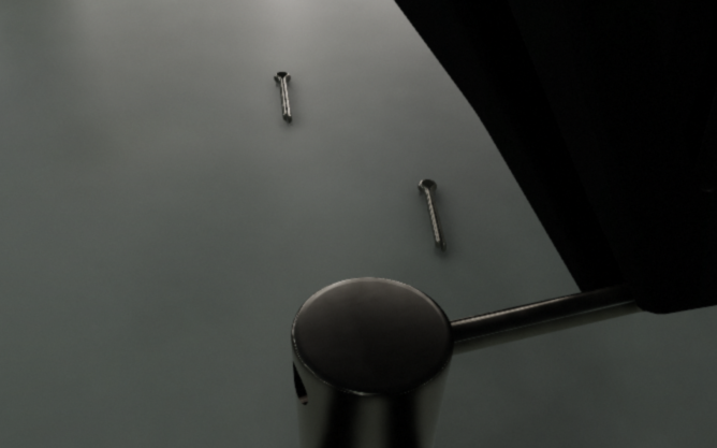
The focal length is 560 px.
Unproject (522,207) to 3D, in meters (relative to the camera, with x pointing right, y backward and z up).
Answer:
(0.058, -0.203, 0.005)

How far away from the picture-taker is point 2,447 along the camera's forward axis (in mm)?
118

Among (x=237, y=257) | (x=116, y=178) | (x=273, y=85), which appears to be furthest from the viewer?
(x=273, y=85)

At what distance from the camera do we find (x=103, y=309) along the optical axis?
154mm

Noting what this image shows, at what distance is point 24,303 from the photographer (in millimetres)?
155

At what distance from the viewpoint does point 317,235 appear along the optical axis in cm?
18.5

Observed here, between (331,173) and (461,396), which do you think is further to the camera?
(331,173)

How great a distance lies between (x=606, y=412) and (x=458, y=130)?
0.479 ft

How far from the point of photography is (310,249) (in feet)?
0.588

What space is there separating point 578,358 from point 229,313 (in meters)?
0.094

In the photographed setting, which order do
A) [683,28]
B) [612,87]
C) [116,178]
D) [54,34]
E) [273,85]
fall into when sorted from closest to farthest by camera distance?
[612,87], [683,28], [116,178], [273,85], [54,34]

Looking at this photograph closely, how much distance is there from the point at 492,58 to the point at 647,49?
0.020 m

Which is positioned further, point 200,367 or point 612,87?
point 200,367

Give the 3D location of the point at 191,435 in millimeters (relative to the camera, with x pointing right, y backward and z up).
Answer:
(-38, -122, -48)

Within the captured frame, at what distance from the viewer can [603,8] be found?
6.2 cm

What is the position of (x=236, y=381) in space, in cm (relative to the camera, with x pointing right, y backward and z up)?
(-3.0, -13.5, -3.9)

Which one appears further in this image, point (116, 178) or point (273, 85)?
point (273, 85)

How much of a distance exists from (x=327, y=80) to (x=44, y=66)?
6.00 inches

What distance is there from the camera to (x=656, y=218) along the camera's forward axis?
68mm

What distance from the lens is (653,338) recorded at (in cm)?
15.3

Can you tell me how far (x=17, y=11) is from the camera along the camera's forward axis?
0.376 metres

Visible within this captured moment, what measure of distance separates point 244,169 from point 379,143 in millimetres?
58

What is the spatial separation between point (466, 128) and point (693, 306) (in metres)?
0.188
